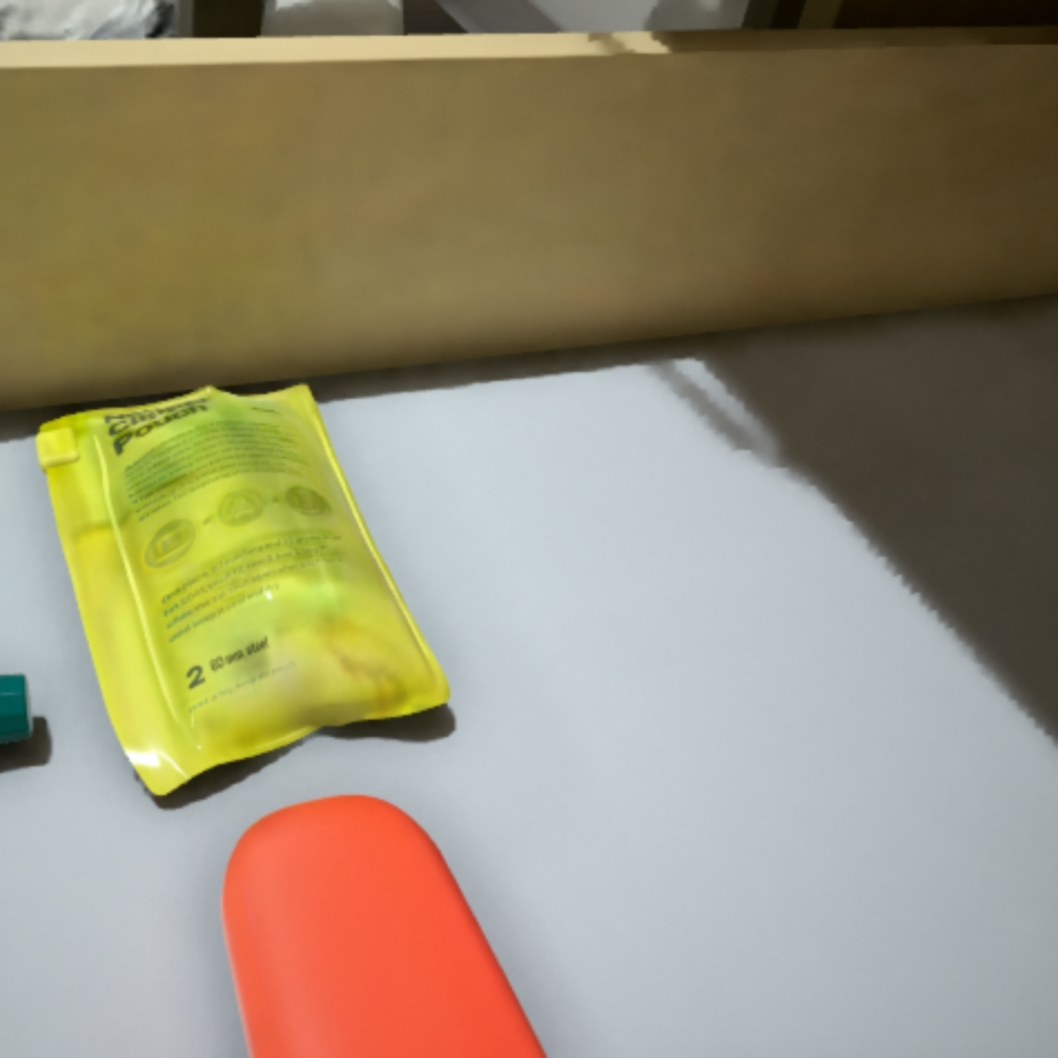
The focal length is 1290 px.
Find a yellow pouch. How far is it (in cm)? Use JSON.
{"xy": [288, 582], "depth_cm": 23.3}
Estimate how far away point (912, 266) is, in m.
0.369
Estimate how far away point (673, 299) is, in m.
0.343
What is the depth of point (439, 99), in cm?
27.7
